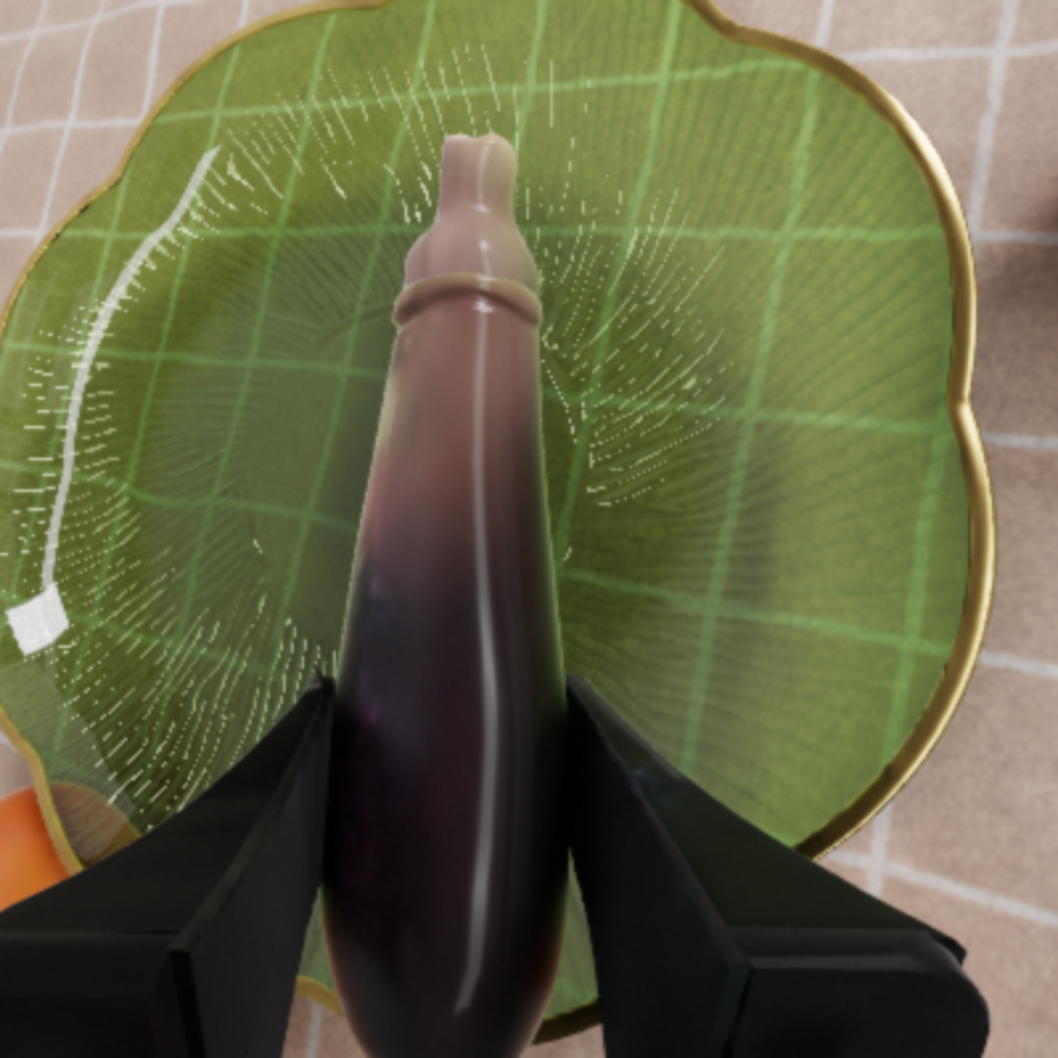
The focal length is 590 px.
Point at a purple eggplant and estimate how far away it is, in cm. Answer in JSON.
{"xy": [464, 622], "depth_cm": 9.5}
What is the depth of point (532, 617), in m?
0.099
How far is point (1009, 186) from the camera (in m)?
0.135
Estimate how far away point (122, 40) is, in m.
0.235
